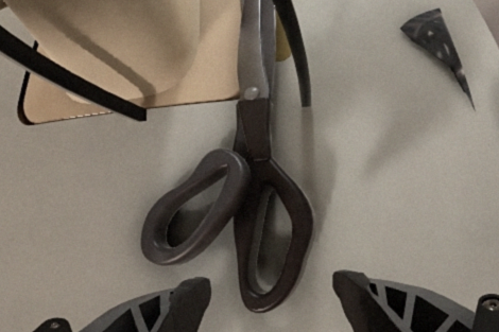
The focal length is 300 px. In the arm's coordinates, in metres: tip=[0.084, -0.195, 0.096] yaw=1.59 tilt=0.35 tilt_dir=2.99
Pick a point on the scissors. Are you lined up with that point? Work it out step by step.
Scissors: pixel (254, 118)
Spot straight below the gripper: (261, 281)
Offset right in the image ≈ 0.000 m
Offset up in the image ≈ 0.087 m
Image right, in the arm's axes = (cos(yaw), sin(yaw)) = (cos(1.59), sin(1.59)) = (-0.019, 1.000)
Image up, in the arm's axes = (-sin(yaw), cos(yaw)) = (-1.000, -0.019)
Move = offset right × image right + offset up × image up = 0.000 × (-0.019, 1.000) + 0.087 × (-1.000, -0.019) = (-0.087, -0.002) m
New position = tip + move = (0.084, -0.195) + (-0.087, -0.002) = (-0.003, -0.197) m
Length of the move = √((-0.087)² + (-0.002)²) = 0.087 m
Lined up (within 0.02 m)? 0.087 ≥ 0.02, so no
